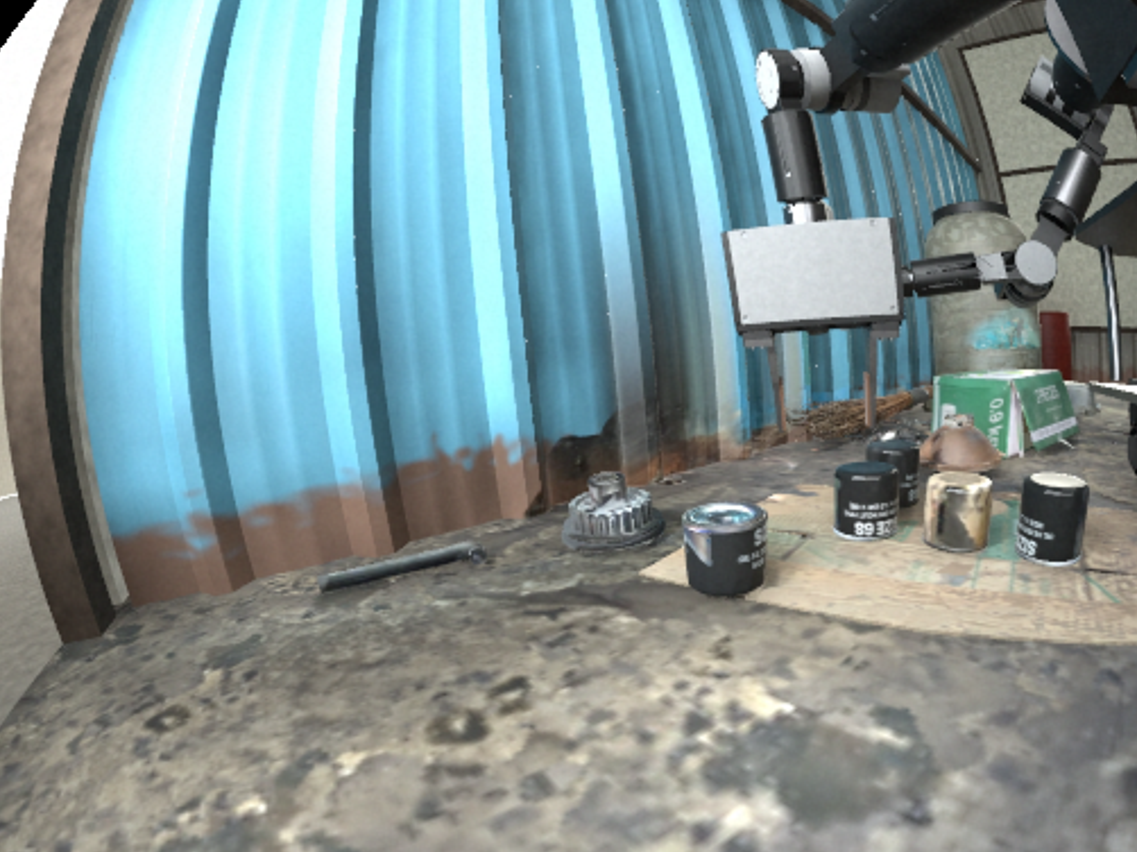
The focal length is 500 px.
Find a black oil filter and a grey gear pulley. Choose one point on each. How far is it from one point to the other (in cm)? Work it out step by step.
Black oil filter: at (728, 569), depth ≈ 35.6 cm
Grey gear pulley: at (621, 531), depth ≈ 50.1 cm
Gap in the image plane ≈ 7.4 cm
Depth gap = 50.1 − 35.6 = 14.5 cm
Distance = √(gap in the image plane² + depth gap²) = √(7.4² + 14.5²) = 16.3 cm
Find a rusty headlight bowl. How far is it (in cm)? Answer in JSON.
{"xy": [945, 449], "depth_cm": 59.4}
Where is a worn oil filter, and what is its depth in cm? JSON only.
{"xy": [961, 510], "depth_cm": 35.1}
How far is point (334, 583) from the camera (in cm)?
44.2
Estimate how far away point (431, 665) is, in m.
0.31
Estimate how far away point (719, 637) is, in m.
0.32
